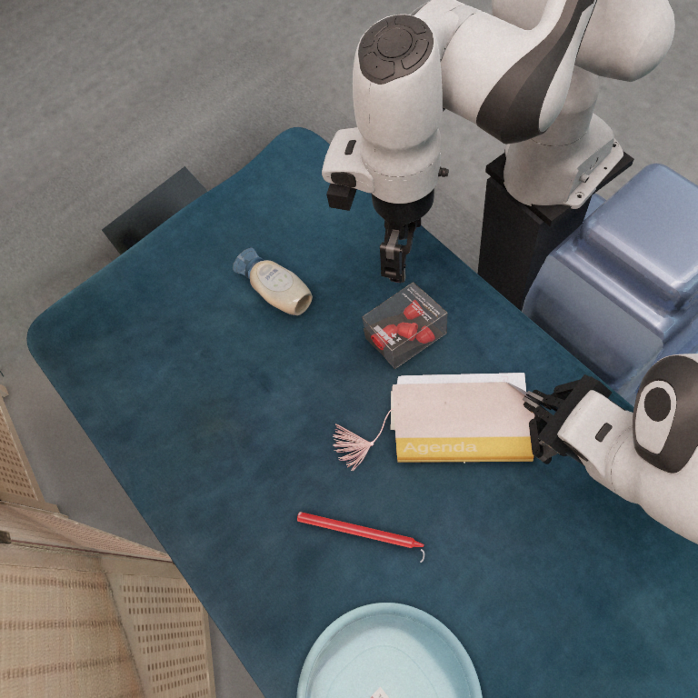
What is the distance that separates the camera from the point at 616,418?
2.213 ft

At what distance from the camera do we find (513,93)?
1.916 feet

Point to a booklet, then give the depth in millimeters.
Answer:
(486, 431), 930 millimeters

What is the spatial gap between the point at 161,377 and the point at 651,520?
32.11 inches

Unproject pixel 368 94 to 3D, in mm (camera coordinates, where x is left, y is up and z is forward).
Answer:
(-18, 234, 580)

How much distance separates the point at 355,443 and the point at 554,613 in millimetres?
373

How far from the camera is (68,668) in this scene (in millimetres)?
1012

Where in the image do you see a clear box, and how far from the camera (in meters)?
(408,334), 0.996 meters

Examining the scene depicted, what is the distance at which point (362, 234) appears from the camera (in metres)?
1.178

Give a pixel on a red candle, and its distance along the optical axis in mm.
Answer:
(344, 526), 946 mm

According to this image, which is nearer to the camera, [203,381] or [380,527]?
[380,527]

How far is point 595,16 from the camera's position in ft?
2.635

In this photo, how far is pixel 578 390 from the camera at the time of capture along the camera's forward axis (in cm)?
71.0

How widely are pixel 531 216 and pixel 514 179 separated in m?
0.074

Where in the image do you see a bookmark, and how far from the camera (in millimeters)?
(359, 442), 1007 millimeters

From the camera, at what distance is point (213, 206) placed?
125.2 cm

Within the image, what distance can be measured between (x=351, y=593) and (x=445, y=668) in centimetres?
17.6

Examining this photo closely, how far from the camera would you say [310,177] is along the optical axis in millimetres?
1250

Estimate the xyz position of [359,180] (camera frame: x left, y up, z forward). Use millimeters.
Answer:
(-12, 187, 700)

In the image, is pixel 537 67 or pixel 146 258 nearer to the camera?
pixel 537 67

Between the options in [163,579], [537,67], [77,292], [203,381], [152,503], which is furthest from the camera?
[163,579]

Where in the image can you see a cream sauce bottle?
(274, 277)
